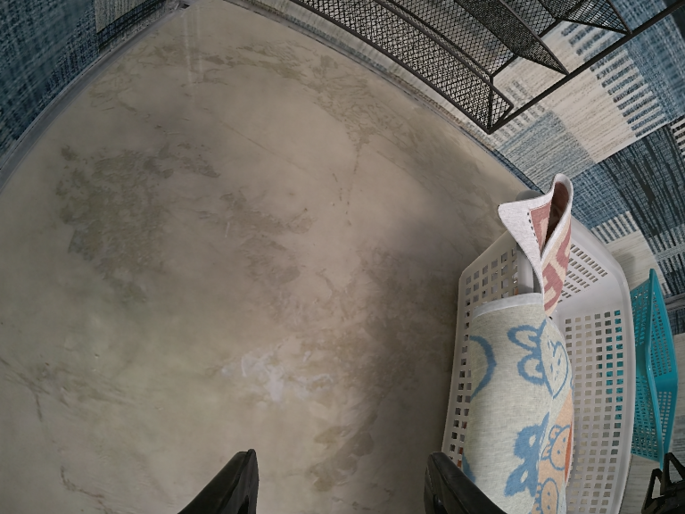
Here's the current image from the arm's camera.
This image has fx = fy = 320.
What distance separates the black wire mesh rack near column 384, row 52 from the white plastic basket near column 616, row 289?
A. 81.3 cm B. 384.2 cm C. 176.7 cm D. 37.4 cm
D

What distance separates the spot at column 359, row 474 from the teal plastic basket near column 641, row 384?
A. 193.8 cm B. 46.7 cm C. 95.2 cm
B

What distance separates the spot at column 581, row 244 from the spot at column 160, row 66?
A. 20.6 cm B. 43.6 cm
B

